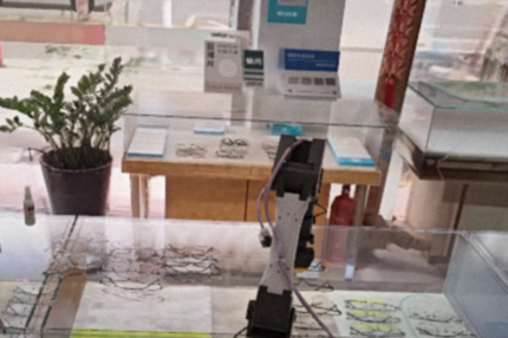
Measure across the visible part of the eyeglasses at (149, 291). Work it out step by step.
Real size ≈ 5.7 cm
Edge pixels: (135, 290), (159, 292)
Size in the image = √((159 − 135)² + (292 − 290)²) = 24 px
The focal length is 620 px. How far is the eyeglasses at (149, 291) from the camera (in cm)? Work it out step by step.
Depth = focal length × real size ÷ size in the image = 620 × 5.7 ÷ 24 = 147.2 cm
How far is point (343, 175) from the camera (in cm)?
290.8
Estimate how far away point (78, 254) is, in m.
1.560
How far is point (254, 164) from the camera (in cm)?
291.2
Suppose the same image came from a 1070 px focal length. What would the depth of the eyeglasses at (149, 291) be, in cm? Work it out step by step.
Depth = focal length × real size ÷ size in the image = 1070 × 5.7 ÷ 24 = 254.1 cm
